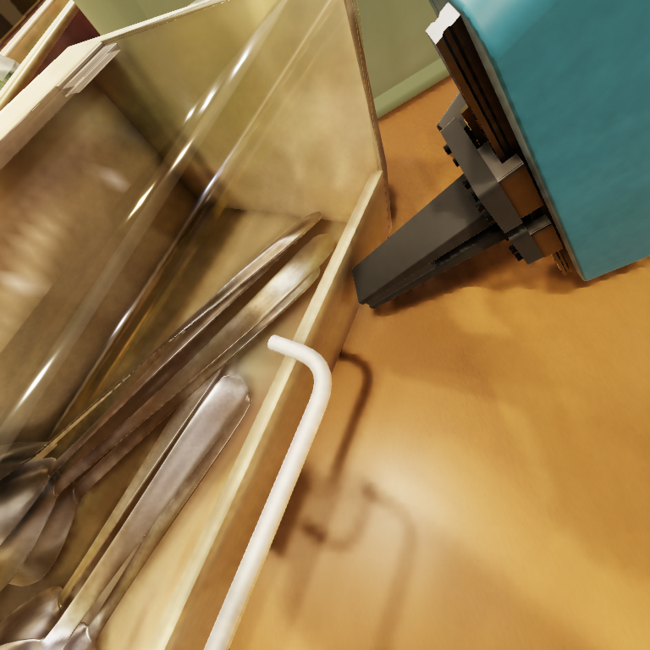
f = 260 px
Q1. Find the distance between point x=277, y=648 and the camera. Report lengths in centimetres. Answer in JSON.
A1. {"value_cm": 12.8}

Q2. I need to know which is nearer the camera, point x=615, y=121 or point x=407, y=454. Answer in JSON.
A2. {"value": "point x=615, y=121"}

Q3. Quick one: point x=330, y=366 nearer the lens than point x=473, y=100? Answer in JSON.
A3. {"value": false}

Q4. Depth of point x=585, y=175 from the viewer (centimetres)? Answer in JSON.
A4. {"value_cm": 7.2}

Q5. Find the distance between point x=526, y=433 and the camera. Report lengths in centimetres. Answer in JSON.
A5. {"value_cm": 13.2}

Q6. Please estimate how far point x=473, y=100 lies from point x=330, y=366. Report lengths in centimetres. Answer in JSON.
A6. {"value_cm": 13.5}

